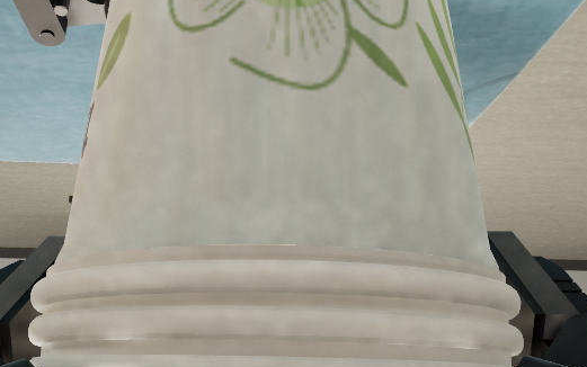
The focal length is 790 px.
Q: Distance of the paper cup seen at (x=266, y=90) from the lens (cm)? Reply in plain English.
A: From the look of it, the paper cup seen at (x=266, y=90) is 10.0 cm from the camera.
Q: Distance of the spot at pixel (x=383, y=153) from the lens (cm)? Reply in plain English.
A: From the look of it, the spot at pixel (x=383, y=153) is 10.0 cm from the camera.
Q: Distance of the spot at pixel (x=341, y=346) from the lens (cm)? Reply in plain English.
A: From the look of it, the spot at pixel (x=341, y=346) is 8.9 cm from the camera.
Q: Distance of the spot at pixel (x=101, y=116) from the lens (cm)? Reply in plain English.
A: From the look of it, the spot at pixel (x=101, y=116) is 11.2 cm from the camera.
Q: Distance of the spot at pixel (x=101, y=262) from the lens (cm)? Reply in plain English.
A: From the look of it, the spot at pixel (x=101, y=262) is 9.7 cm from the camera.
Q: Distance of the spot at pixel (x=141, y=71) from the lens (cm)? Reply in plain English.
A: From the look of it, the spot at pixel (x=141, y=71) is 10.7 cm from the camera.
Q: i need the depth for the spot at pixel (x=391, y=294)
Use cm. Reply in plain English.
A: The camera is separated from the spot at pixel (x=391, y=294) by 9.1 cm.
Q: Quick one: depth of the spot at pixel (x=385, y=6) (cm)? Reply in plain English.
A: The range from the camera to the spot at pixel (x=385, y=6) is 10.9 cm.
